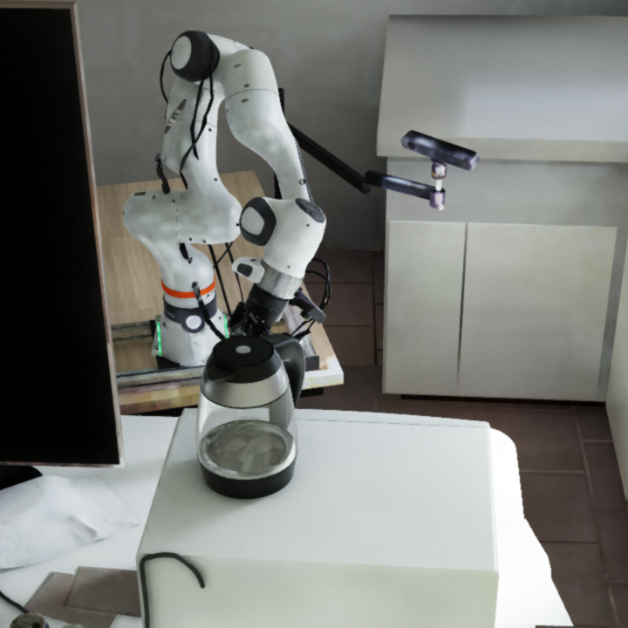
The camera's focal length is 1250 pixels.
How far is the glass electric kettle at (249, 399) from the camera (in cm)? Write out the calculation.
True size ≈ 24.4 cm
Opposite edges: (241, 494), (256, 336)
Size in pixels = √((256 - 241)² + (494 - 336)²) = 159 px
Distance from the camera = focal length · true size / size in pixels = 1250 · 24.4 / 159 = 191.8 cm
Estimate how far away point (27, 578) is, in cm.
222.7
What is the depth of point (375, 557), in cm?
181.1
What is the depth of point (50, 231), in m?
1.540
